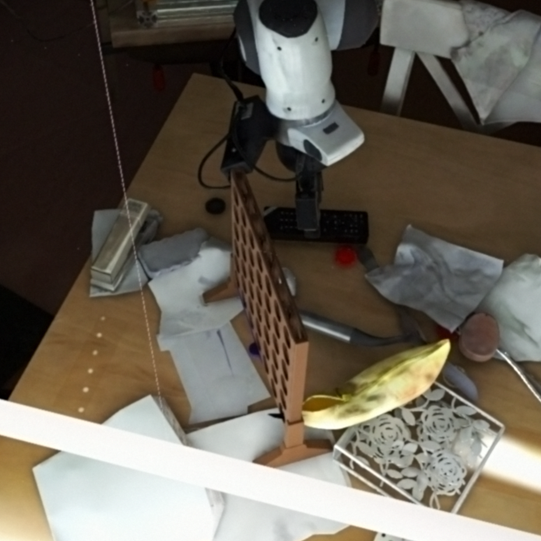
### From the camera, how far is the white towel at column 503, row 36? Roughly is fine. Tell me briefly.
51 inches from the camera.

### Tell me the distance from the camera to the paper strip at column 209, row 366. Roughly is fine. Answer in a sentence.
Its depth is about 42 inches.

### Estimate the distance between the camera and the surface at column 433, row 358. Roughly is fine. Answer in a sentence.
It's 38 inches away.

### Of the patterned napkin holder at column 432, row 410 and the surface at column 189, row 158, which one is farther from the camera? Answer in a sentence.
The farther one is the surface at column 189, row 158.

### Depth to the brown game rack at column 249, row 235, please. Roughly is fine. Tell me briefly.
36 inches, roughly.

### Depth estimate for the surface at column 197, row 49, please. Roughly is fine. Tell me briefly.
63 inches.

